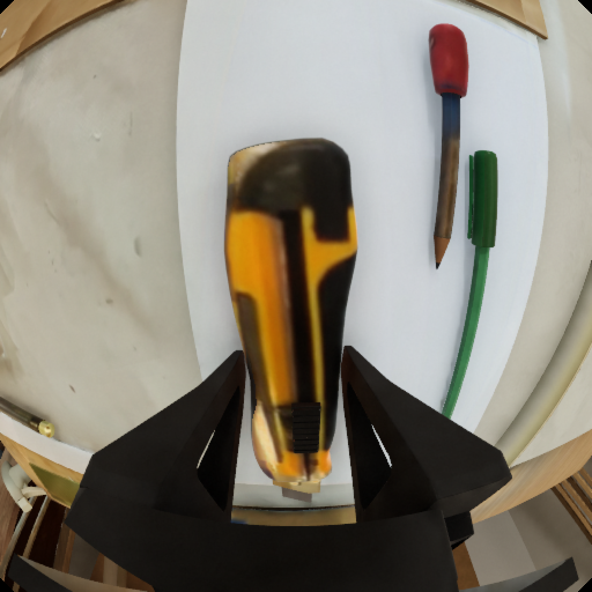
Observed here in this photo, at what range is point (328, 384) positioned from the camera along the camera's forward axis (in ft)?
0.321

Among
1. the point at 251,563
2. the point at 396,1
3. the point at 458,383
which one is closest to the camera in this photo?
the point at 251,563

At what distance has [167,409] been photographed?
63 millimetres

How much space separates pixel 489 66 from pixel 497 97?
0.015 meters

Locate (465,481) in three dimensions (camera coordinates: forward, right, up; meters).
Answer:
(0.035, 0.029, -0.032)

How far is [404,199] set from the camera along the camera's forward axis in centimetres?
9.3

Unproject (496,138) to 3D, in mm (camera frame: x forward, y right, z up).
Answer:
(82, 82, 65)

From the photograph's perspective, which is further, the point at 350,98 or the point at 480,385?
the point at 480,385

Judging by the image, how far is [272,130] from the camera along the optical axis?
0.276 ft

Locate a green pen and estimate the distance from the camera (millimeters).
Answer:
(466,338), 107 millimeters

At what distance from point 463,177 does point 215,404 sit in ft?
0.384

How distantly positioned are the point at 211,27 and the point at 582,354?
0.806 feet

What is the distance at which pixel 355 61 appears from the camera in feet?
0.243

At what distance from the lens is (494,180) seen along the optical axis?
0.260 ft

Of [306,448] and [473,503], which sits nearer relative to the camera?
[473,503]

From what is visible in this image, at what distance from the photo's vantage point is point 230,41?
0.230 feet

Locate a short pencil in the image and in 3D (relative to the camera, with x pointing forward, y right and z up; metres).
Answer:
[451, 171], at (0.081, 0.054, 0.043)

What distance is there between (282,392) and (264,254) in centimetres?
5.1

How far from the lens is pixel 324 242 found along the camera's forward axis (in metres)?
0.079
